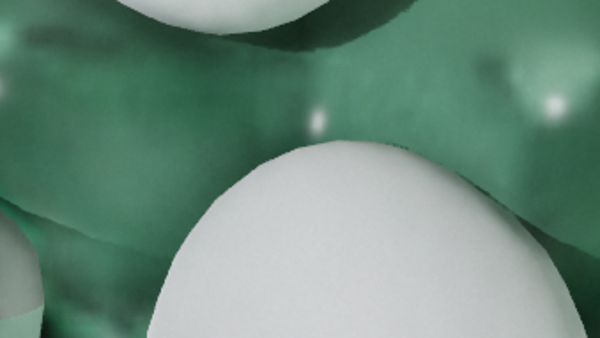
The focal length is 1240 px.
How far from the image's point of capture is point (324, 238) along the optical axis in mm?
105

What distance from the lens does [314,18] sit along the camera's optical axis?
0.141 m

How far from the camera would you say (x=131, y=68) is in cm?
11.5

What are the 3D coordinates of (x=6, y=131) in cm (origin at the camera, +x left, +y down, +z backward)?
(2.5, -0.3, -10.8)

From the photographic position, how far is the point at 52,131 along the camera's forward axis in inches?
4.29

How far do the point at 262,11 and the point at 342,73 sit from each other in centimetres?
1.7

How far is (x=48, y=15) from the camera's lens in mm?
112

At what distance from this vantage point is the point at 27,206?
117 mm

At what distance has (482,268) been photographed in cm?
10.4

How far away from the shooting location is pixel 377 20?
0.135 m

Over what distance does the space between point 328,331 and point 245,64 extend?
4.2 centimetres

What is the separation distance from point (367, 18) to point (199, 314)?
4.5 cm

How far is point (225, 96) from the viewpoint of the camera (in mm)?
128

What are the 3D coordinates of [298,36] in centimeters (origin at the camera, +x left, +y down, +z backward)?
(0.0, -1.5, -13.9)

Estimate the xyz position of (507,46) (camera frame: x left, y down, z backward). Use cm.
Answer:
(-1.9, -1.1, -11.4)

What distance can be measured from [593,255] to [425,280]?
0.100ft
